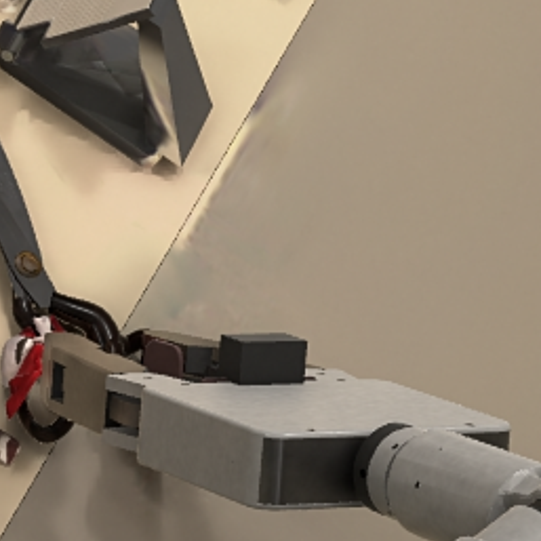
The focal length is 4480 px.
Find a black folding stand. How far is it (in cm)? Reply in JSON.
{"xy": [95, 41], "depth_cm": 261.5}
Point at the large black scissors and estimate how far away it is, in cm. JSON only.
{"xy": [13, 224], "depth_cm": 251.0}
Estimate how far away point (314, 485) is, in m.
2.208
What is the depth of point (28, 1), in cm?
260.9
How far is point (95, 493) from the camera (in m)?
2.465
